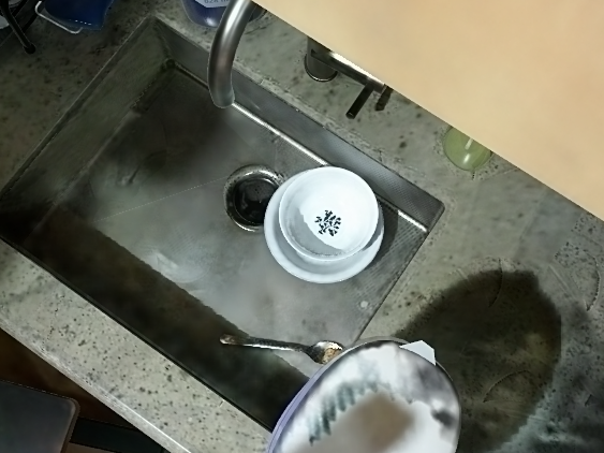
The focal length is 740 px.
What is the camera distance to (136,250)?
1157 millimetres

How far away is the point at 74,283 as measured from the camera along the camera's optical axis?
113.9 cm

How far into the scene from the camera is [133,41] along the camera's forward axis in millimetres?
1099

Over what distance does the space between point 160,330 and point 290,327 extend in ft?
0.65

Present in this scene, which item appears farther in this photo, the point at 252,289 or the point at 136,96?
the point at 136,96

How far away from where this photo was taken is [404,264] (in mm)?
1139

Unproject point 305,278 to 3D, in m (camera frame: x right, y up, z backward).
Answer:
(0.005, -0.077, -1.091)

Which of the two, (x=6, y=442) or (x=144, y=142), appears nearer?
(x=6, y=442)

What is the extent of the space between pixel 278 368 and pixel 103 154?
446mm

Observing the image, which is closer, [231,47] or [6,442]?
[231,47]

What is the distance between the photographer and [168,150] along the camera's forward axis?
1.20 metres

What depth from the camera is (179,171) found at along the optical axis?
1190mm

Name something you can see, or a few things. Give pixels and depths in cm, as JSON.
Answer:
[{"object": "white bowl", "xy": [310, 215], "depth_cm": 115.3}, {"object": "water filter pitcher", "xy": [372, 338], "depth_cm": 72.4}, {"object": "pitcher lid", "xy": [389, 399], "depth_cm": 68.6}]

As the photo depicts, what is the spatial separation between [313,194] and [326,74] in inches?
7.76

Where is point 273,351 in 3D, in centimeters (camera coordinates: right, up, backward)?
(-4.4, -18.9, -111.0)

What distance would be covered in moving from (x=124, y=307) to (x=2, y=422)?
0.813ft

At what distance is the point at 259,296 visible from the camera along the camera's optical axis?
1.13 m

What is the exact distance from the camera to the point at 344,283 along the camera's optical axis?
1.14m
